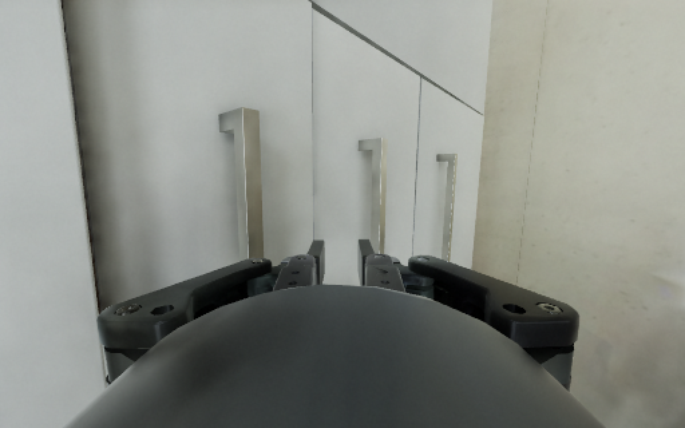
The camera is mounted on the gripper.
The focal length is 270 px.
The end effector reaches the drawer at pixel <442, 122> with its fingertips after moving 0.178 metres to the right, 0.143 metres up and 0.330 metres forward.
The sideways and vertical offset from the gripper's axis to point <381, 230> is 0.046 metres to the right and 0.012 metres down.
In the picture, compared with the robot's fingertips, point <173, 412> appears lower.
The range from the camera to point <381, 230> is 0.302 metres.
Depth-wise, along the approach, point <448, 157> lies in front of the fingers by 0.305 metres.
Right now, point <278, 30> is 0.184 metres from the gripper tips.
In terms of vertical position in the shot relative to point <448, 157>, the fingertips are further down.
